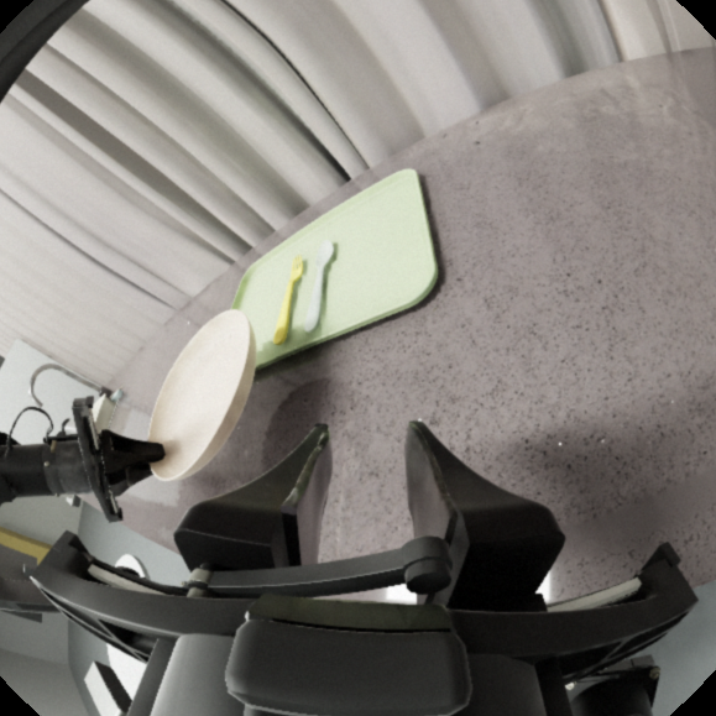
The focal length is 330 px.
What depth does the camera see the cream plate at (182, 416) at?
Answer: About 13.7 inches
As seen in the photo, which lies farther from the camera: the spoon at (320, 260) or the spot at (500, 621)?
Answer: The spoon at (320, 260)
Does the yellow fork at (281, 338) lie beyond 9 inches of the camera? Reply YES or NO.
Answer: YES
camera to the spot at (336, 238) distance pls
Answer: About 18.1 inches
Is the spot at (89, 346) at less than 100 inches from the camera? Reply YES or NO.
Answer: YES
